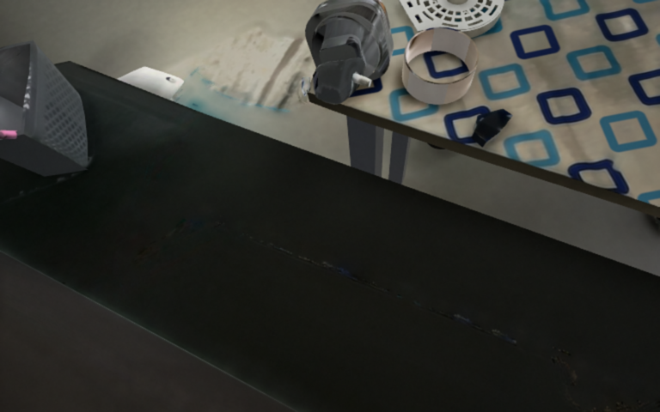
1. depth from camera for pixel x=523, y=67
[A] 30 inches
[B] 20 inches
[B] 20 inches
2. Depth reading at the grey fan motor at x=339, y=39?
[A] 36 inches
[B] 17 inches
[B] 17 inches
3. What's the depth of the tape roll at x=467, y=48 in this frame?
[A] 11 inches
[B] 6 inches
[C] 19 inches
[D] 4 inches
[C] 19 inches
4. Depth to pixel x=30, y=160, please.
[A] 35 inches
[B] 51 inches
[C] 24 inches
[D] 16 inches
[C] 24 inches
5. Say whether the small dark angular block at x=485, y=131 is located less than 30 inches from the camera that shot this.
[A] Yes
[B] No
[A] Yes
